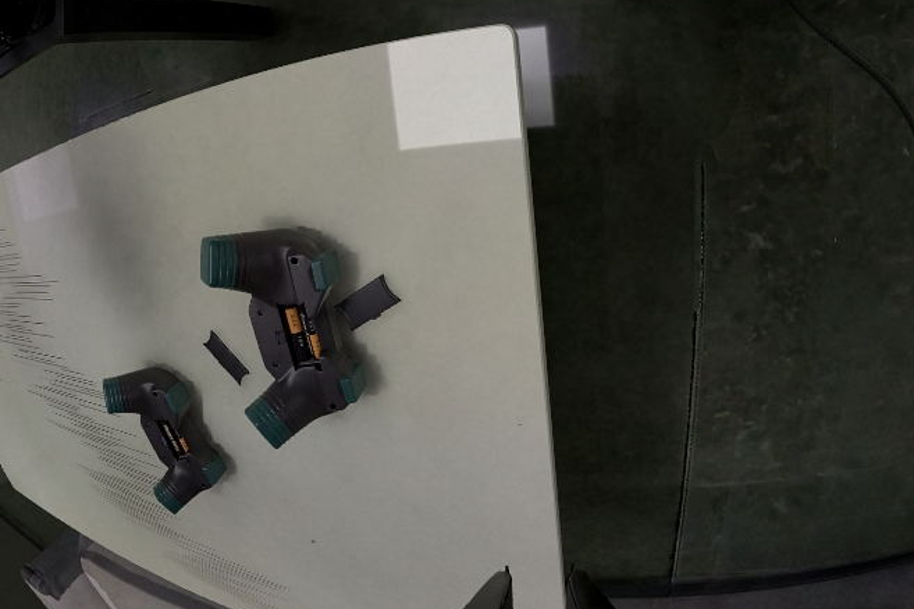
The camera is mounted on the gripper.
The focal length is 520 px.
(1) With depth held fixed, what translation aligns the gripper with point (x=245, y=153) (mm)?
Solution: 207 millimeters to the left, 149 millimeters up
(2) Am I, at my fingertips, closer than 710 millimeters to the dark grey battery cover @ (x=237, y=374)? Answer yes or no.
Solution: yes
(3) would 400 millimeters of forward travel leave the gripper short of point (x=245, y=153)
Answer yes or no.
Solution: no
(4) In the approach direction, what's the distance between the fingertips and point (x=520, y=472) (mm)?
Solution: about 249 millimeters
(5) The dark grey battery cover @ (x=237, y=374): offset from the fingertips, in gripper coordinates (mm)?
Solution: 259 millimeters to the left, 30 millimeters down, 273 millimeters forward
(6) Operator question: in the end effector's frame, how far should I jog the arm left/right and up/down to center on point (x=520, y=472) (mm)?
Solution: 11 millimeters to the left, 91 millimeters down
